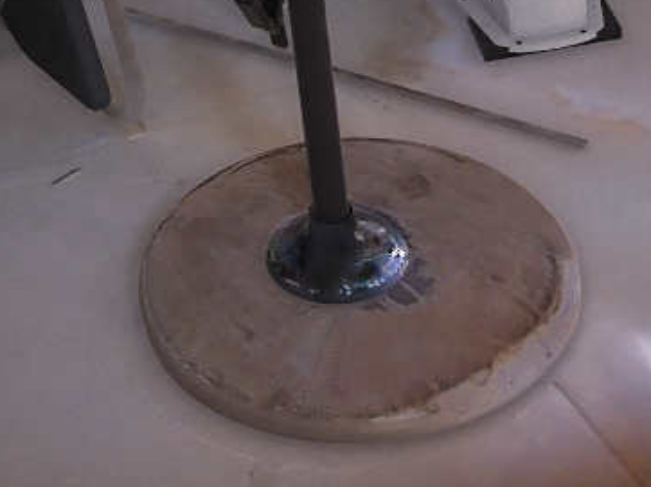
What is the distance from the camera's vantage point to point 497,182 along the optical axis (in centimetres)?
189.1

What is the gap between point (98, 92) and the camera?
208.2 cm

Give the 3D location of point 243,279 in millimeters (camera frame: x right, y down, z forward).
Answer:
(-83, 37, 1787)

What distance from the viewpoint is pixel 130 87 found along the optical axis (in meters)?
2.028

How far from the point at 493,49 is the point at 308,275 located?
514mm

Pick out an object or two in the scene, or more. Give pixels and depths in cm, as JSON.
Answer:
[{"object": "long metal rod", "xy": [412, 92], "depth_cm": 208.6}]

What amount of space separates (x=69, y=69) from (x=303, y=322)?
55.2 centimetres

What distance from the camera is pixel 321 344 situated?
1704 mm

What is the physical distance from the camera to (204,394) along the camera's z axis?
66.23 inches

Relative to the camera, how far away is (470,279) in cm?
176.4

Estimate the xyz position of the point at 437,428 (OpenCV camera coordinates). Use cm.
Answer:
(10.4, 17.1, 162.9)

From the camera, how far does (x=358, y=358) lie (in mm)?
1685

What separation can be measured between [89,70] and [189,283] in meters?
0.396

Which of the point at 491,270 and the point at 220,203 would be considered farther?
the point at 220,203

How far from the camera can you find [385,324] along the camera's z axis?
5.639 feet

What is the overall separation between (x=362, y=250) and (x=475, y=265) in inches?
4.58

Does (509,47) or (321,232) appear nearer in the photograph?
(321,232)

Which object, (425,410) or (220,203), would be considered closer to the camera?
(425,410)
